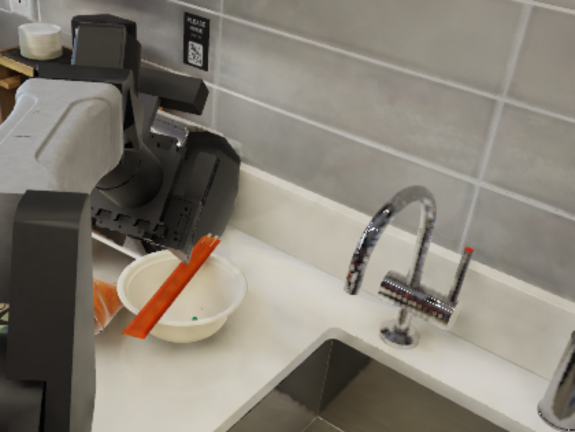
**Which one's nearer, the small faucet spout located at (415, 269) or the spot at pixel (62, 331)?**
The spot at pixel (62, 331).

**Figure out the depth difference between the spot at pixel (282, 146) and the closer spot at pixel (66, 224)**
27.0 inches.

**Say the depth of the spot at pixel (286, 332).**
33.4 inches.

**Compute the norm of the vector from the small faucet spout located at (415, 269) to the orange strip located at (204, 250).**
10.5 inches.

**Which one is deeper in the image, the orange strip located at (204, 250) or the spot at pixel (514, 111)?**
The orange strip located at (204, 250).

